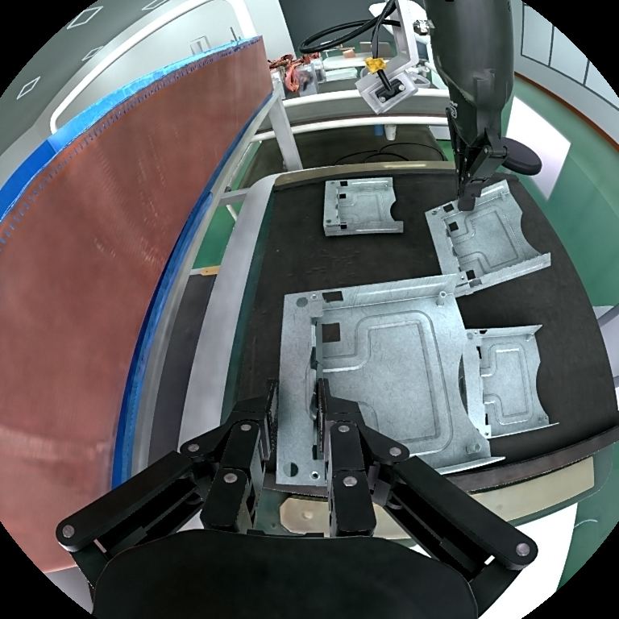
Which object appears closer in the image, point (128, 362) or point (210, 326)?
point (128, 362)

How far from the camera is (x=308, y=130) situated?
0.798 meters

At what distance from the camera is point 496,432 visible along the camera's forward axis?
193mm

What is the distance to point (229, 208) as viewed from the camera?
1187 millimetres

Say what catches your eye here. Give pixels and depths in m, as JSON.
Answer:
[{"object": "silver metal accessory", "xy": [486, 238], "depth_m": 0.232}]

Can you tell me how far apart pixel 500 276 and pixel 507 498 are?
0.748 feet

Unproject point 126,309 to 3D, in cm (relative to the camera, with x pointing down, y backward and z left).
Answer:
(0.0, -9.3, 8.0)

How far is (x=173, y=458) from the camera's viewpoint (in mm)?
64

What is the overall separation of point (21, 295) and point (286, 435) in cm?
12.4

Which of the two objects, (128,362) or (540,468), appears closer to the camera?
(128,362)

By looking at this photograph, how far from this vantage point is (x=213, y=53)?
0.090 metres

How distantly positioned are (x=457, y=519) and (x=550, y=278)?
38.5 centimetres

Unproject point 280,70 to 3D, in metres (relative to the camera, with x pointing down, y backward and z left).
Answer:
(-1.173, -0.878, 0.144)

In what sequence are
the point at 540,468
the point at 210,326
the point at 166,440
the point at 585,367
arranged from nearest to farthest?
the point at 540,468, the point at 585,367, the point at 210,326, the point at 166,440

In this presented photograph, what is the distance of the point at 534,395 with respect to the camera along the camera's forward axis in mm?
196

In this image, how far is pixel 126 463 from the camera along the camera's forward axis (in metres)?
0.087

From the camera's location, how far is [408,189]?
401 mm

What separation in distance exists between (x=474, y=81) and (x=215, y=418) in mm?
466
